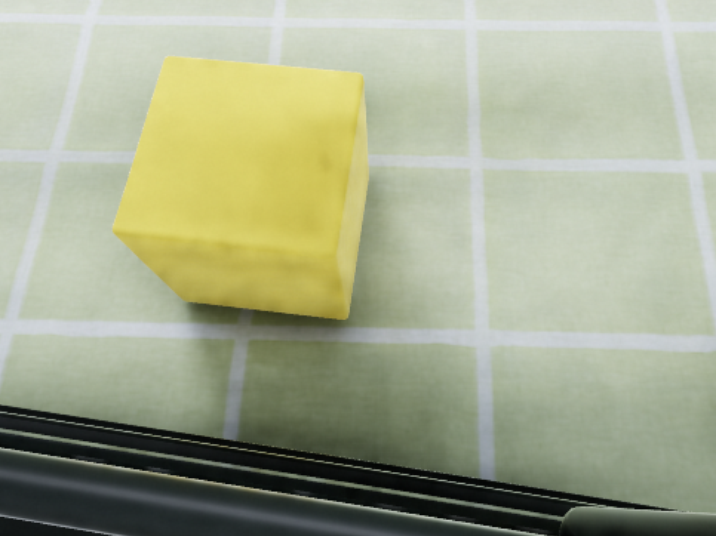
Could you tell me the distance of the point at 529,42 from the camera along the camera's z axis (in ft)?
0.464

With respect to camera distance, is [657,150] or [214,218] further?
[657,150]

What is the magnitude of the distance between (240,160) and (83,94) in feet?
0.237

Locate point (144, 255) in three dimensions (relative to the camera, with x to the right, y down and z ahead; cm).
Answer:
(-3.5, -0.2, 9.6)

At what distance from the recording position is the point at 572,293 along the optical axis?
11.9cm

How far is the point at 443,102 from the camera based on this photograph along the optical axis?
0.448 feet

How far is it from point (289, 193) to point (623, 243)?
0.074m

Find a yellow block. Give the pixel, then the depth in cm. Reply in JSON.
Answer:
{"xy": [220, 171], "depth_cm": 9.2}

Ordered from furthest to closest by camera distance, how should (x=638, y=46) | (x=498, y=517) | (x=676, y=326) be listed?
(x=638, y=46) > (x=676, y=326) > (x=498, y=517)

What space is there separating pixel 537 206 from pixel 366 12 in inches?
2.58

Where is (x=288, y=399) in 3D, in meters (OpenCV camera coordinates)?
(-0.013, 0.025, 0.113)

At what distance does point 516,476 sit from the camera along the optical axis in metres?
0.107

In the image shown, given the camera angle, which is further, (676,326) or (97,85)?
(97,85)

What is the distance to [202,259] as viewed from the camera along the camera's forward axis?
95 mm

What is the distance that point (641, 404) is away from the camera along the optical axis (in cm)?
11.0

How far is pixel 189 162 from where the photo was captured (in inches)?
3.64

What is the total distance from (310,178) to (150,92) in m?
0.071

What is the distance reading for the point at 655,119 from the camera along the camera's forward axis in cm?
13.3
